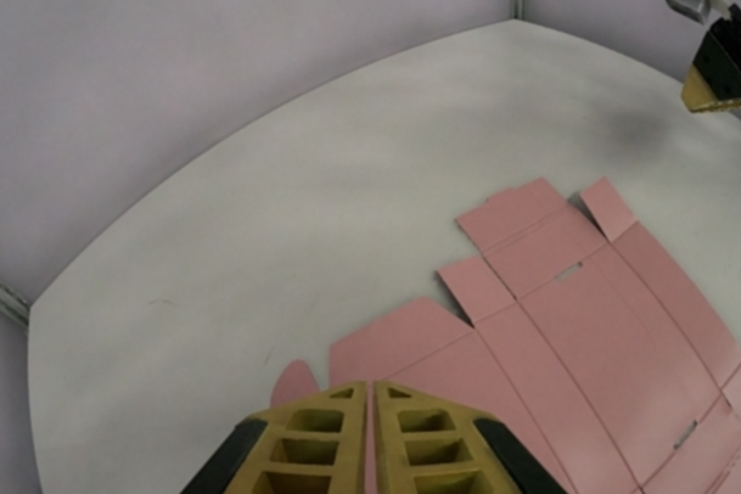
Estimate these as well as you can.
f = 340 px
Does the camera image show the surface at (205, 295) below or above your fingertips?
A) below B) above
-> B
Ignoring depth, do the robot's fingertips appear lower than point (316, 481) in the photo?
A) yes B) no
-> B
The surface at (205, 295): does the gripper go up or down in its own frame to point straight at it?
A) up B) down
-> B
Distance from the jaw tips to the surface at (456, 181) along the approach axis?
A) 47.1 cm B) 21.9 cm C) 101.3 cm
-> B
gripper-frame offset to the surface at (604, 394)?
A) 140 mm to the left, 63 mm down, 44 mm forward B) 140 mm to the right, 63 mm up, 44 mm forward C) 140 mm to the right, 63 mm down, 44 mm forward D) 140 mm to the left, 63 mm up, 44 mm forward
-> C
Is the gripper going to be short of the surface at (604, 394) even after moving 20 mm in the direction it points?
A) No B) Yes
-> B
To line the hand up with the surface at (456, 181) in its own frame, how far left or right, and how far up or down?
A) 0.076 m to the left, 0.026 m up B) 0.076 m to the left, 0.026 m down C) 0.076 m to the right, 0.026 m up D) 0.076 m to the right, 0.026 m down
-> C
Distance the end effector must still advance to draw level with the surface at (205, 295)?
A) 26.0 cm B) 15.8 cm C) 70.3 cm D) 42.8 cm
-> B
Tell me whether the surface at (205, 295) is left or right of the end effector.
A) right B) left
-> B
